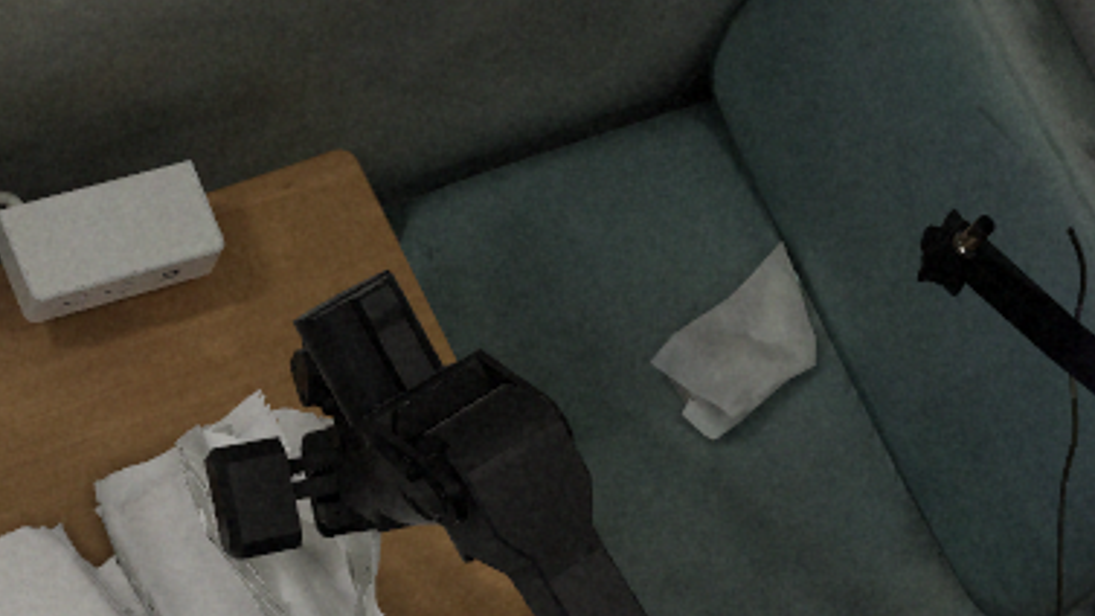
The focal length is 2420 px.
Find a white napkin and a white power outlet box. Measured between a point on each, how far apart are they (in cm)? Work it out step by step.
White napkin: pixel (730, 379), depth ≈ 217.7 cm
White power outlet box: pixel (74, 257), depth ≈ 163.8 cm
Offset across the image ≈ 45.8 cm
Depth offset = 217.7 − 163.8 = 53.9 cm
Total distance = √(offset across the image² + depth offset²) = √(45.8² + 53.9²) = 70.7 cm
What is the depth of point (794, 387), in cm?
222.9
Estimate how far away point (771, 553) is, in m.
2.170
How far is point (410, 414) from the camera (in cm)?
120.2
